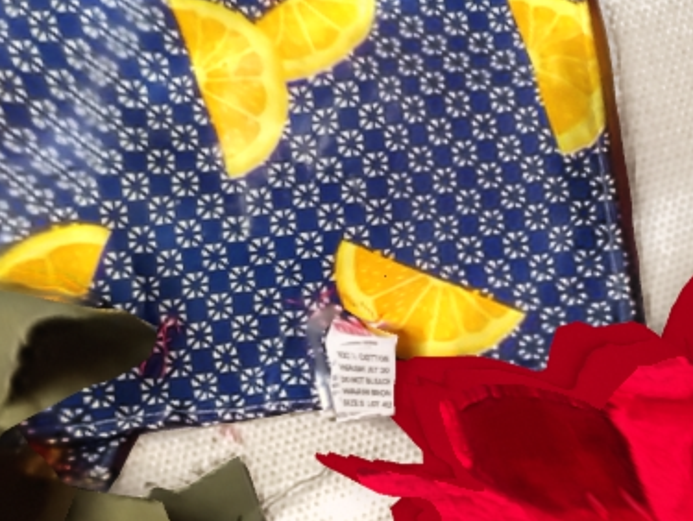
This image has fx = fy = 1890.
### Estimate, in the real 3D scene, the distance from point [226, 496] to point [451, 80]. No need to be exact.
approximately 19 cm

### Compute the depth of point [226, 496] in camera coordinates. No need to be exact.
approximately 73 cm

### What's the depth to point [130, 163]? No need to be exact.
approximately 74 cm

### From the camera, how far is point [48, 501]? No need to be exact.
approximately 72 cm

